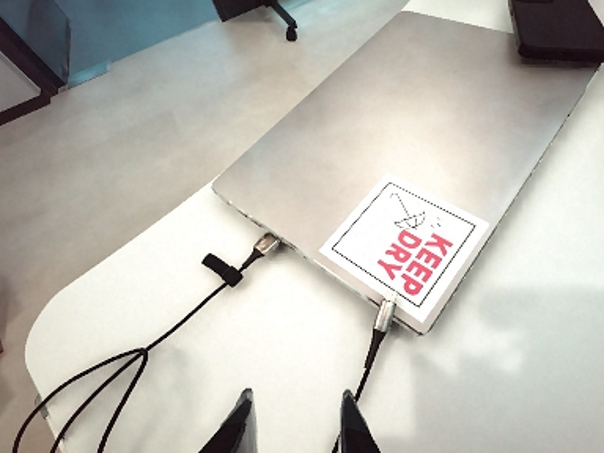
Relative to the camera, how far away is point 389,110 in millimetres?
311

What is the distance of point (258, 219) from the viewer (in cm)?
28.1

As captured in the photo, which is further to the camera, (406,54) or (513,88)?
(406,54)

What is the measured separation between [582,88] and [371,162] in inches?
7.83

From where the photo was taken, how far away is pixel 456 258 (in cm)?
22.1

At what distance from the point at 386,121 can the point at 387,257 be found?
14.0 cm

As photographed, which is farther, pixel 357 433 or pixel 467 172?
pixel 467 172

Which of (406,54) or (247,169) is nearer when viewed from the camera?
(247,169)

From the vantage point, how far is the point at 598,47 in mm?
272

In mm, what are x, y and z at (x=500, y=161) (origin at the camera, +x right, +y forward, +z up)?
(160, 253, 53)

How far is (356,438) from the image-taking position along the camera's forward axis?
0.078m

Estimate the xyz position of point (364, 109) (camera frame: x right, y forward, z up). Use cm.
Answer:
(6.1, 32.1, 11.5)

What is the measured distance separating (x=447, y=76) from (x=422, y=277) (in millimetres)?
218

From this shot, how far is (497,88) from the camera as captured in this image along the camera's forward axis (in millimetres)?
293

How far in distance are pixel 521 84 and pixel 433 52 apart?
98 millimetres

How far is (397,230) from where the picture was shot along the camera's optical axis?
24.4 cm

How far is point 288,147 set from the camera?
31.8cm
